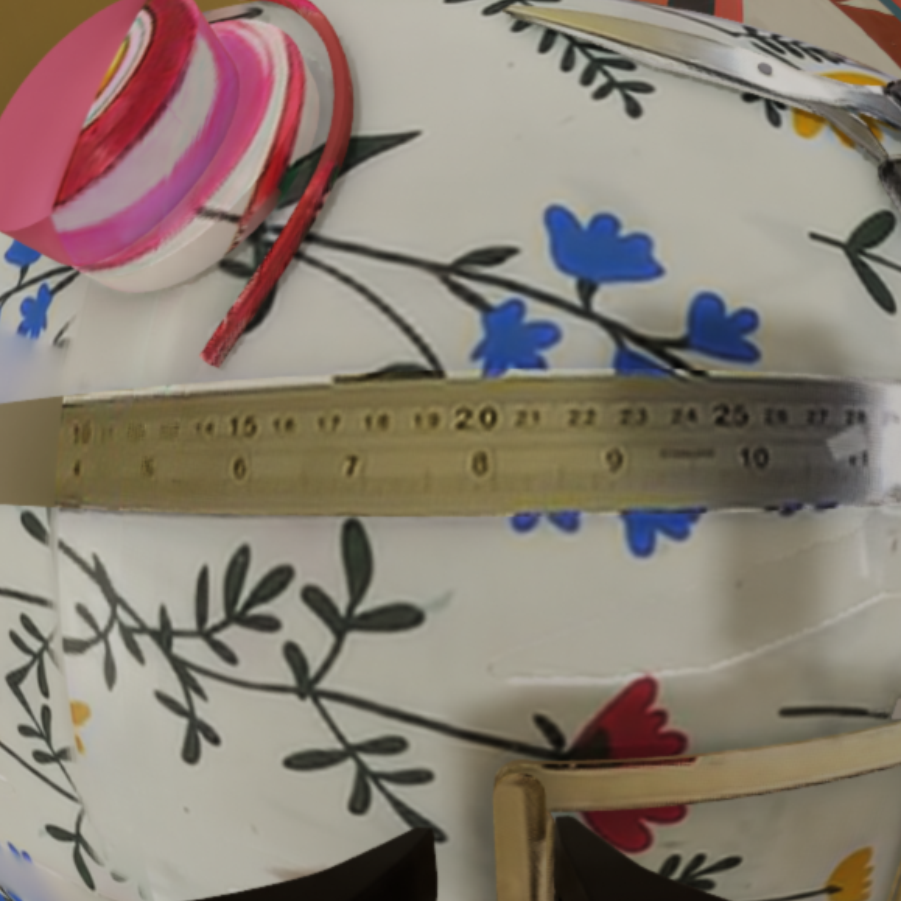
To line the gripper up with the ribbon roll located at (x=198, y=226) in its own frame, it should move 6.7 cm to the left and 11.9 cm up.
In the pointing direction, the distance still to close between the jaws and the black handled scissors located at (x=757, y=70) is 2.3 cm.
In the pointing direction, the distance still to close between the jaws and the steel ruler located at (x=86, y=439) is 2.5 cm.
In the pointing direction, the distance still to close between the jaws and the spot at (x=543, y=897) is 2.0 cm.
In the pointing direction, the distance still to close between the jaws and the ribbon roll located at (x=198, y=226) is 1.5 cm.
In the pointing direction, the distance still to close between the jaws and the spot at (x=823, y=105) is 2.5 cm.
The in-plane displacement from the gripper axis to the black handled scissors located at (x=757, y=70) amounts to 6.5 cm to the right and 16.9 cm up.
